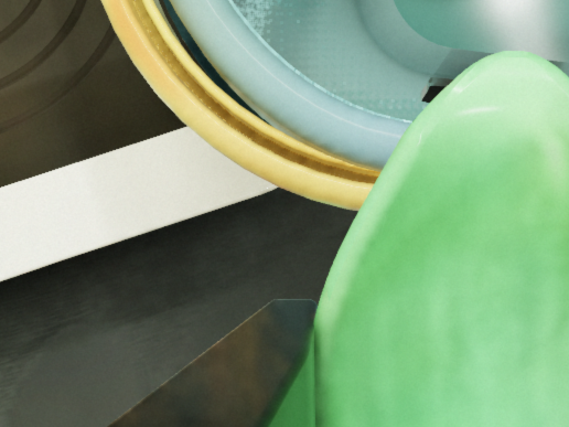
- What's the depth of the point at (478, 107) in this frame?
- 9.4 cm
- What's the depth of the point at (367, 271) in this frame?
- 10.0 cm
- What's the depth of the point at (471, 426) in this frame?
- 11.1 cm
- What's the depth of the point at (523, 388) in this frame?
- 10.9 cm
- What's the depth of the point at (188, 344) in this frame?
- 30.3 cm
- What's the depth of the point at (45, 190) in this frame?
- 27.2 cm
